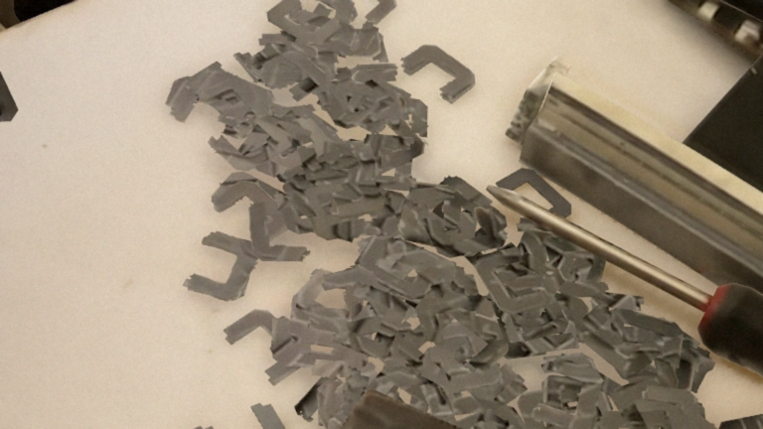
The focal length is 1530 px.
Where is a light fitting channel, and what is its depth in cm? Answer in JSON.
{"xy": [588, 134], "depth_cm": 54.1}
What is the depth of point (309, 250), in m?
0.51
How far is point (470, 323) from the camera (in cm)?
49.0
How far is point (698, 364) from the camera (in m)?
0.50
